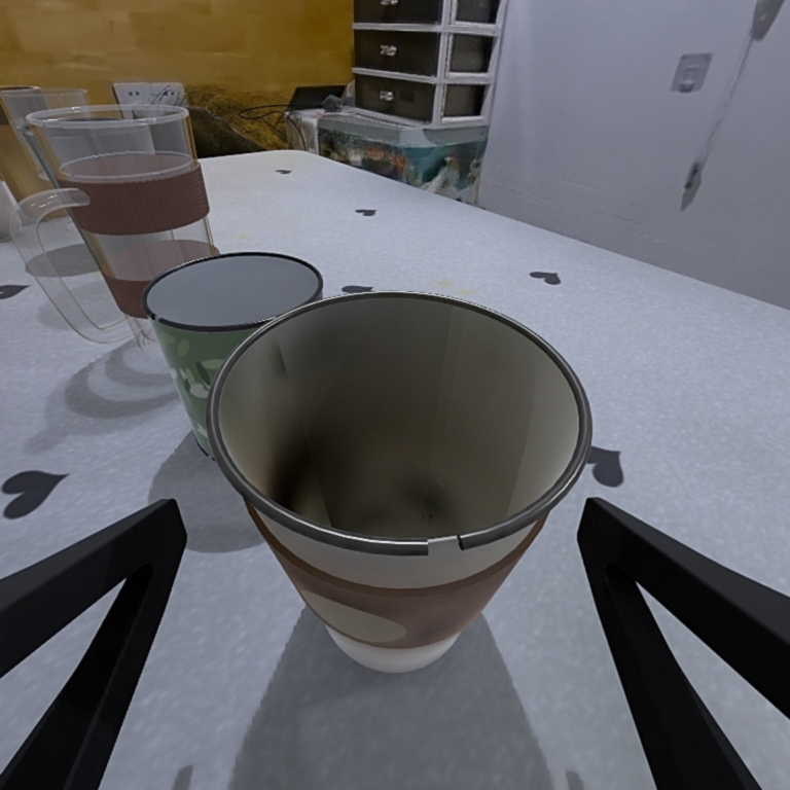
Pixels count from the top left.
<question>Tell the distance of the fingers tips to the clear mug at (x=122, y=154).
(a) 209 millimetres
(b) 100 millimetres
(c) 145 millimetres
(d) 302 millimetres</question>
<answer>a</answer>
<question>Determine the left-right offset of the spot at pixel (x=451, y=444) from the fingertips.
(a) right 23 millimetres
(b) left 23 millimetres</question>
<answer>a</answer>
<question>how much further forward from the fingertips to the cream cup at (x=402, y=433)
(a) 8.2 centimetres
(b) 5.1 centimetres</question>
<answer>b</answer>
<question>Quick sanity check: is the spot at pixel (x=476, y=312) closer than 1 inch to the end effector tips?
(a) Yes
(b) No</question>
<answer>b</answer>
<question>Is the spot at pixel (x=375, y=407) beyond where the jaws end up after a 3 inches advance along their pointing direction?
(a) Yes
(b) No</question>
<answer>b</answer>
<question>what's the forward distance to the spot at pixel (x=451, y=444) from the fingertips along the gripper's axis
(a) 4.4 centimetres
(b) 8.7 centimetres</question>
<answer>a</answer>
